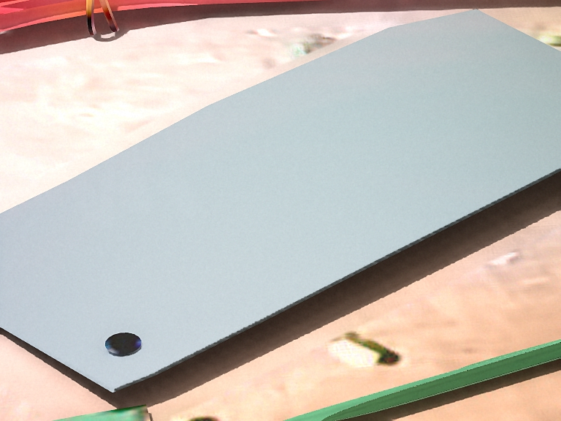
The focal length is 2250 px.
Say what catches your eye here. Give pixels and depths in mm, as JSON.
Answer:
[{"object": "steel cleaver", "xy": [166, 211], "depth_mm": 604}]

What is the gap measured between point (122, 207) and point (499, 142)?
0.106 meters

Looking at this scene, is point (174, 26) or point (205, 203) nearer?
point (205, 203)

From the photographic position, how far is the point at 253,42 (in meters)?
0.692

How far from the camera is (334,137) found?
24.83 inches

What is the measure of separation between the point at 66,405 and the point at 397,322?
3.43 inches

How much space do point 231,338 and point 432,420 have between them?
0.194ft

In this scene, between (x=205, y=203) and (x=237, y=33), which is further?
(x=237, y=33)

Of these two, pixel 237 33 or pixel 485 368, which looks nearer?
pixel 485 368

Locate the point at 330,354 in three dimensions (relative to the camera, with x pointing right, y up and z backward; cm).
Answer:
(1.2, -3.6, -55.7)

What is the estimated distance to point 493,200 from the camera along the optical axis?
0.596 metres

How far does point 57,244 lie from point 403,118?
0.358ft

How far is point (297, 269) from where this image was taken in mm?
573

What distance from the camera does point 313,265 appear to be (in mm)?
574

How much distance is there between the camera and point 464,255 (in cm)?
59.3

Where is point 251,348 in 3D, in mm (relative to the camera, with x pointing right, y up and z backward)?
(-7, -34, -560)

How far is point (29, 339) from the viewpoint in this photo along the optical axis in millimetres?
556

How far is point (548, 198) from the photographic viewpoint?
2.018 ft
